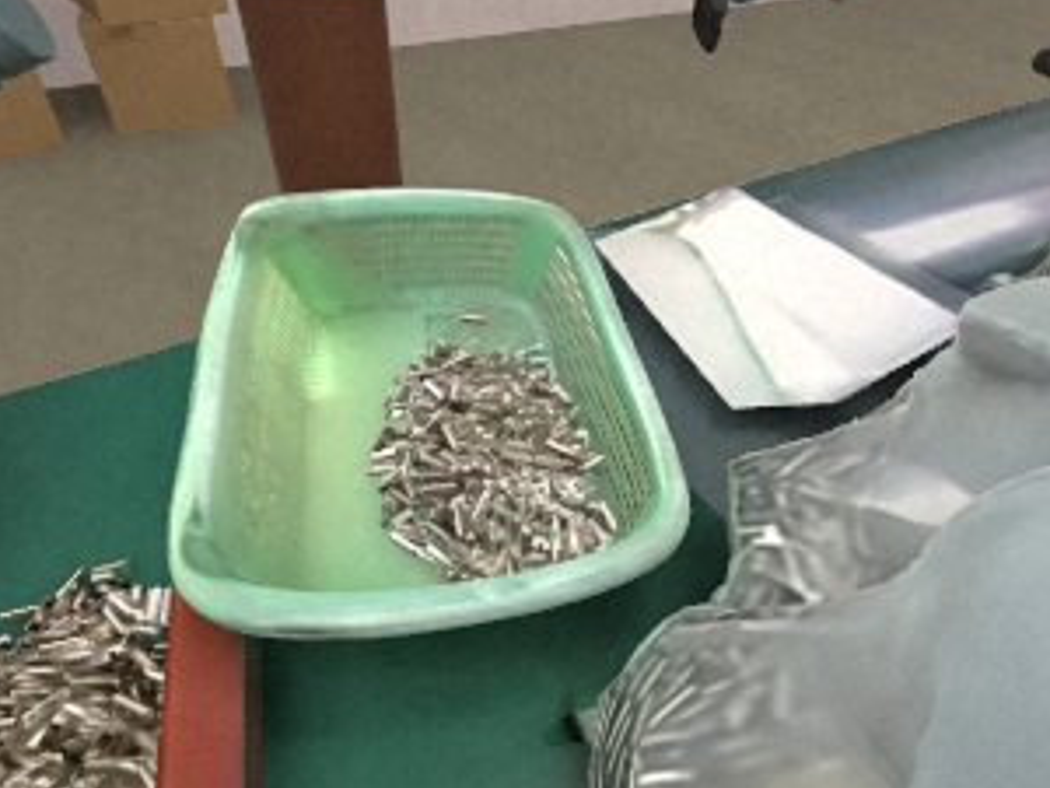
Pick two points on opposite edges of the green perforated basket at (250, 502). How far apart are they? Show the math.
True size ≈ 21.9 cm
Opposite edges: (189, 413), (660, 413)
Apparent size = 660 - 189 = 471 px
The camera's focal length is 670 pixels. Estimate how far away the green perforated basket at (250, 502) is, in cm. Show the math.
Distance = focal length * true size / apparent size = 670 * 21.9 / 471 = 31.2 cm
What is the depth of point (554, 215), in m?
0.45
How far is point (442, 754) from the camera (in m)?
0.28
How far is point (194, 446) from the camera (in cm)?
28.7
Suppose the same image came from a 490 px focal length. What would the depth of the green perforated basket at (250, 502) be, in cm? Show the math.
Distance = focal length * true size / apparent size = 490 * 21.9 / 471 = 22.8 cm
